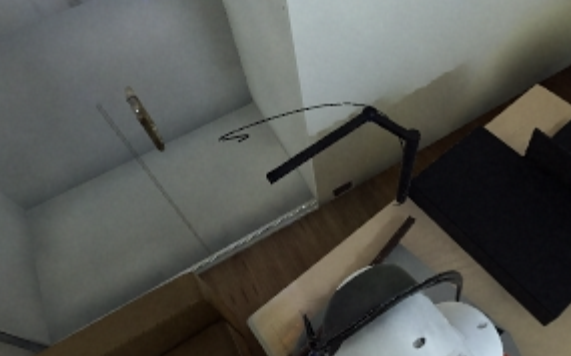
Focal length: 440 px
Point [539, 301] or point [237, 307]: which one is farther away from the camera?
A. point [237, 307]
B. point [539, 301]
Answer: A
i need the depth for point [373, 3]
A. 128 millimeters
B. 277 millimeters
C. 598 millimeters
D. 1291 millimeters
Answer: D
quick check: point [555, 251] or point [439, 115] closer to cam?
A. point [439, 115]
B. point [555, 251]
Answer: B
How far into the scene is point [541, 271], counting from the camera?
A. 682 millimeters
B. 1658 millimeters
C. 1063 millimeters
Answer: C
